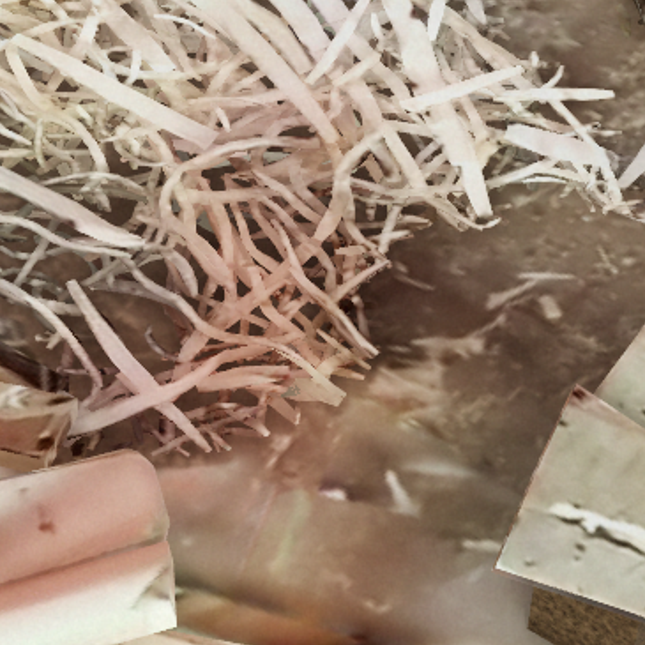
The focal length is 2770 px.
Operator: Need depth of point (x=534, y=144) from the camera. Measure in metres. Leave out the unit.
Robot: 1.38
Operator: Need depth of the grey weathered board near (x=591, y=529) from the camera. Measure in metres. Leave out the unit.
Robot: 1.14
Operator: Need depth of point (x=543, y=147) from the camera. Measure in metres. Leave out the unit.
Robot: 1.38
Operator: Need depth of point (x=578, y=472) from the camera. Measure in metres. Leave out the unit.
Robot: 1.15
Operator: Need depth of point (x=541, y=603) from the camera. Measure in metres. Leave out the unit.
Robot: 1.18
